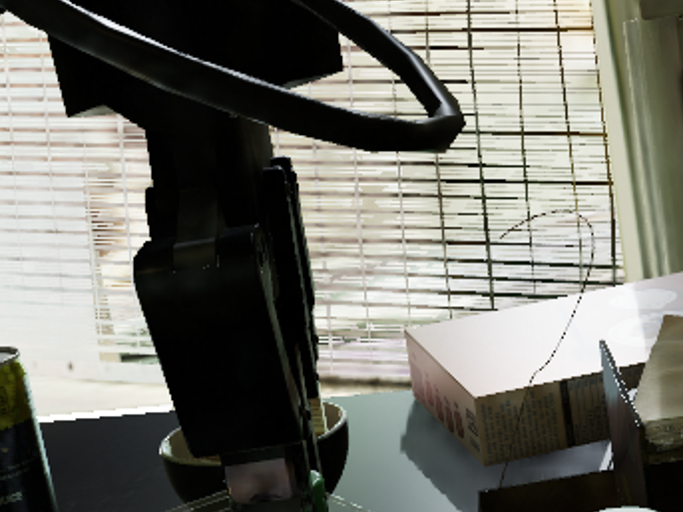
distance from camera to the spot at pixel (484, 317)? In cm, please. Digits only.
107.9
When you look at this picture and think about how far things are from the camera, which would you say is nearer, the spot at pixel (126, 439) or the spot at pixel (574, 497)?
spot at pixel (574, 497)
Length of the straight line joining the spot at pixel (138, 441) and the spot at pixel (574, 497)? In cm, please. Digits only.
60.3
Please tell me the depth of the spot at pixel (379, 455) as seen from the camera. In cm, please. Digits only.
97.3
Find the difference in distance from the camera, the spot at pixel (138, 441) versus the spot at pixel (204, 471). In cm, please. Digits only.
30.1
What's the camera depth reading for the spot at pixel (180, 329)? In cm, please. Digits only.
31.2
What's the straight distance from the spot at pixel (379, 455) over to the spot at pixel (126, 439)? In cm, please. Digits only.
24.1
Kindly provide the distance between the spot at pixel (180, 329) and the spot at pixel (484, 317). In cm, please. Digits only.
78.1
